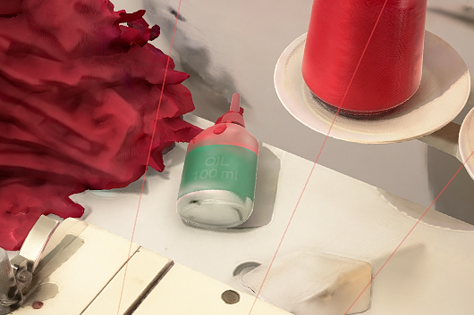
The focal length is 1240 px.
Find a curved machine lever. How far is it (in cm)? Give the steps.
Location: (39, 235)
Edge pixels: (27, 259), (49, 217)
Span in pixels = √((49 − 27)² + (259 − 217)²) = 47 px
Real span ≈ 2.3 cm
Distance from the camera = focal length × real span ÷ span in pixels = 1240 × 2.3 ÷ 47 = 60.7 cm
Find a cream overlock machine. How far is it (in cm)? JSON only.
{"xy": [89, 288], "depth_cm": 57.7}
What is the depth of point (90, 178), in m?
0.89
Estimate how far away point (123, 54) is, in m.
0.93
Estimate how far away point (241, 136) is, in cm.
89.2
